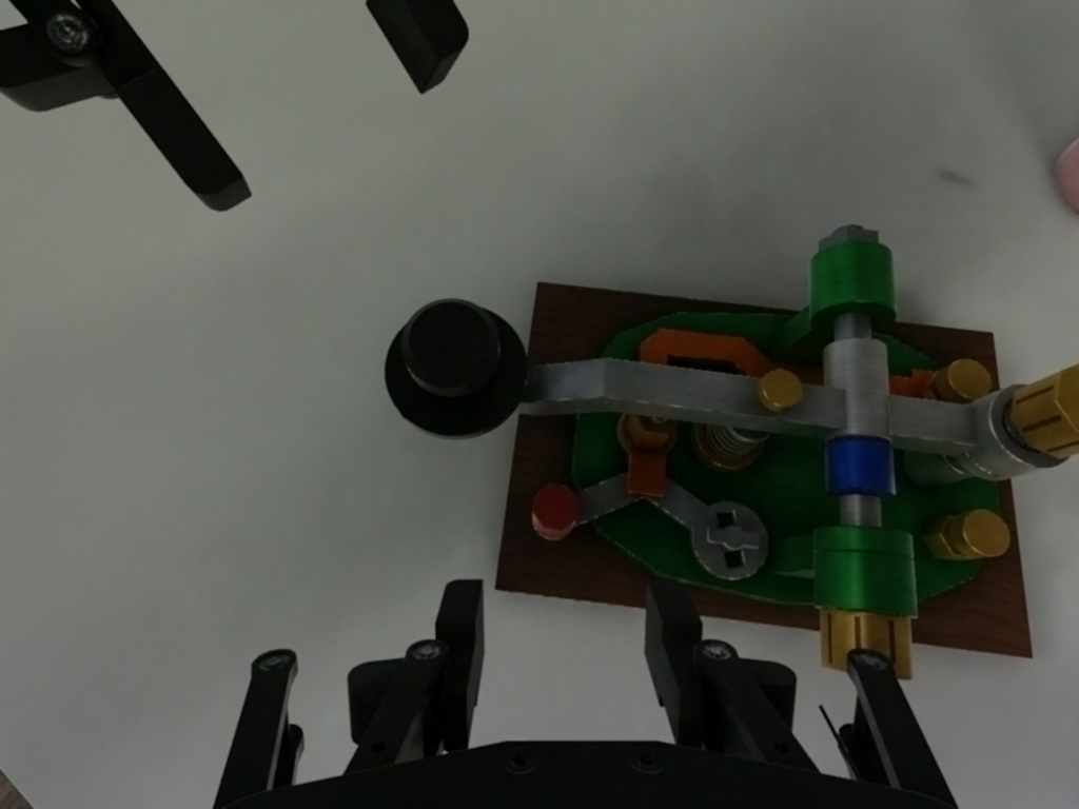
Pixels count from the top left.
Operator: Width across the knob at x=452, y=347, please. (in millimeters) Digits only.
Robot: 25
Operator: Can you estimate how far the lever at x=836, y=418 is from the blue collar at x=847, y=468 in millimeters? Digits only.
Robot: 14
